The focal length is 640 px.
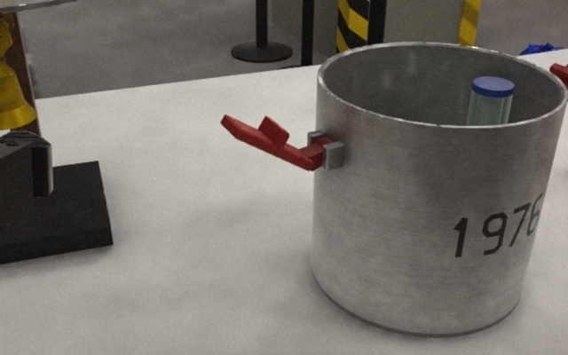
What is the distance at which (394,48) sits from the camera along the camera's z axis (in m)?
0.483

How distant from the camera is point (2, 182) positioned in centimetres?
24.1

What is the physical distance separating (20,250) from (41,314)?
0.223ft

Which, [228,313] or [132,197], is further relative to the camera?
[132,197]

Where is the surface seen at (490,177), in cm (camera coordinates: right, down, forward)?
(11.7, 0.0, 36.5)

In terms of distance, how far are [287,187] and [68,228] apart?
200 mm

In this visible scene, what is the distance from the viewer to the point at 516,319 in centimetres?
44.0

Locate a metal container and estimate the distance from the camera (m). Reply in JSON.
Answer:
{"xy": [459, 208], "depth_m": 0.373}

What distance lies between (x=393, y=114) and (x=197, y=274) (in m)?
0.198

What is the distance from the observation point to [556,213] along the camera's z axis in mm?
562

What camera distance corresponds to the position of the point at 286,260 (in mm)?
497

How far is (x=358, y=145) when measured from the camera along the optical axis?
380 mm

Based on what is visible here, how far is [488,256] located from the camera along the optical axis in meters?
0.395

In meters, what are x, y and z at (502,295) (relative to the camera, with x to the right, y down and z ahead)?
(0.144, 0.078, 0.421)

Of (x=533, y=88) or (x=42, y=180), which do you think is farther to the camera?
(x=533, y=88)

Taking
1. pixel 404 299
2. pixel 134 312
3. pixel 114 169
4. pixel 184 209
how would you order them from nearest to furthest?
pixel 404 299, pixel 134 312, pixel 184 209, pixel 114 169

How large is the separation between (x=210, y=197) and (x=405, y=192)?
24.7 centimetres

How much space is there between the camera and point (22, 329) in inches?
16.80
